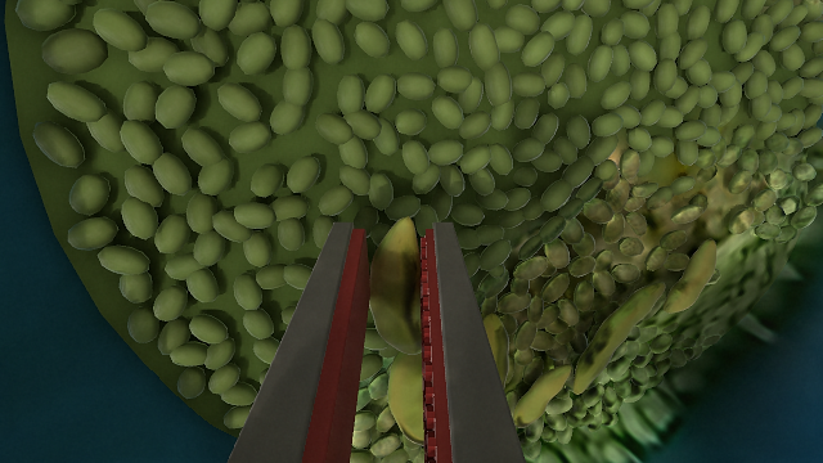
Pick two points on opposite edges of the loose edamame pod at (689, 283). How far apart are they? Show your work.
Actual span ≈ 3.3 cm
Opposite edges: (671, 313), (716, 244)
Span in pixels = sqrt((716 - 671)^2 + (313 - 244)^2) = 82 px
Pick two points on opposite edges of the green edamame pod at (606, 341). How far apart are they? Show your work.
Actual span ≈ 5.1 cm
Opposite edges: (573, 383), (652, 284)
Span in pixels = sqrt((652 - 573)^2 + (383 - 284)^2) = 127 px
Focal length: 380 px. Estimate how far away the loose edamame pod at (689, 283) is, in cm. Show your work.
Depth = focal length * actual span / span in pixels = 380 * 3.3 / 82 = 15.3 cm
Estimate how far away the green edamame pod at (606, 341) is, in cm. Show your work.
Depth = focal length * actual span / span in pixels = 380 * 5.1 / 127 = 15.3 cm
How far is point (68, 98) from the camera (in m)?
0.09
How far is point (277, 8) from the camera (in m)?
0.10
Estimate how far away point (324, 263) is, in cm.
8.0
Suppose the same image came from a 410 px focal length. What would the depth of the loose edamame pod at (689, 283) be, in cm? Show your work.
Depth = focal length * actual span / span in pixels = 410 * 3.3 / 82 = 16.5 cm
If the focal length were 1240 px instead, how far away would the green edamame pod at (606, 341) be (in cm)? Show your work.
Depth = focal length * actual span / span in pixels = 1240 * 5.1 / 127 = 49.8 cm
